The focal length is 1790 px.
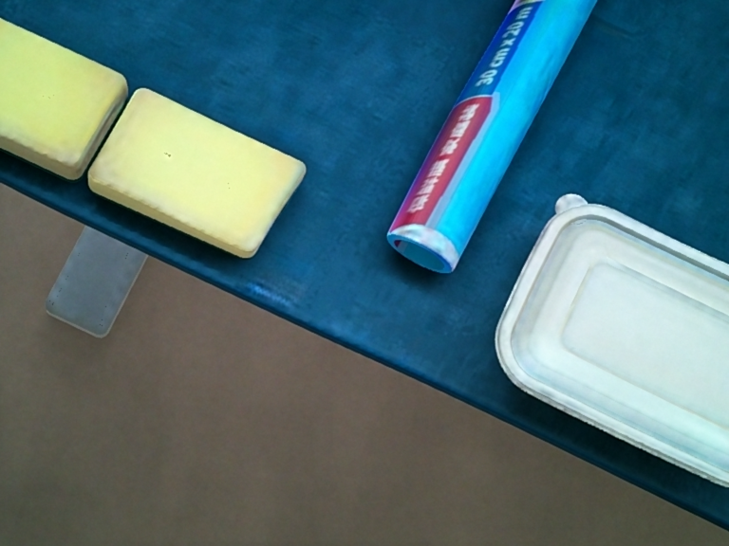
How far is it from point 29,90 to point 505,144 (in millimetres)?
291

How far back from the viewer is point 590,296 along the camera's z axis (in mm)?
1058

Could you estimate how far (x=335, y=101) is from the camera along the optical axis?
1131 mm

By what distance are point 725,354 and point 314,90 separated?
0.30 m

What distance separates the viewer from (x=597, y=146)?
1.14 m

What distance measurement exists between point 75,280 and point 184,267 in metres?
0.74

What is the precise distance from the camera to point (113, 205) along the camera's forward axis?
1100 mm

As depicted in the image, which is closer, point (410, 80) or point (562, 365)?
point (562, 365)

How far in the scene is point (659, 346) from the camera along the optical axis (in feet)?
3.46

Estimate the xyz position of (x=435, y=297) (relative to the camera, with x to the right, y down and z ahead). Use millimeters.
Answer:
(44, 15, 1105)

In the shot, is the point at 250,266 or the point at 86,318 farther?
the point at 86,318

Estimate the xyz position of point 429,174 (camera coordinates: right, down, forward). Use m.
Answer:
(0.040, -0.060, 1.087)

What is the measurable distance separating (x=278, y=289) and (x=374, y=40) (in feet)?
0.58

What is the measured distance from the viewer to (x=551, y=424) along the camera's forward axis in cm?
109.2

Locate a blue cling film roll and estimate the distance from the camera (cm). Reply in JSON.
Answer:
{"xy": [495, 131], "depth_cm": 109.2}

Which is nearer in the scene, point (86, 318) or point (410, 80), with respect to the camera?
point (410, 80)

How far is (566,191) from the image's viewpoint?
3.709ft

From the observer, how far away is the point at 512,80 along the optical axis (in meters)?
1.10
